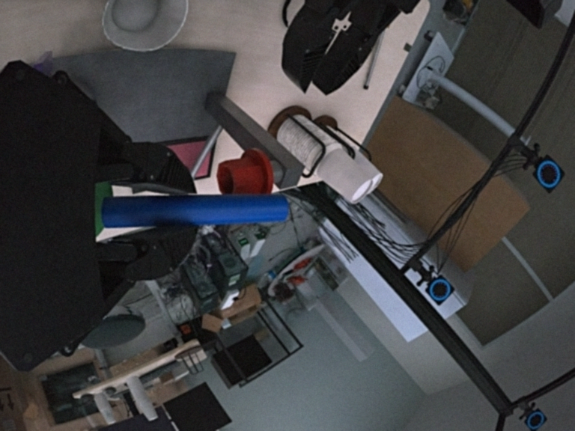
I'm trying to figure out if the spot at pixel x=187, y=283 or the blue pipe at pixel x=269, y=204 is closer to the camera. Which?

the blue pipe at pixel x=269, y=204

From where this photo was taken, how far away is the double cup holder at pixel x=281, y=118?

44 cm

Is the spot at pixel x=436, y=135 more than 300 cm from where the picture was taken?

no

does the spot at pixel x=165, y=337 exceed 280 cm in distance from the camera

no

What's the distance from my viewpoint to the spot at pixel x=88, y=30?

16 cm

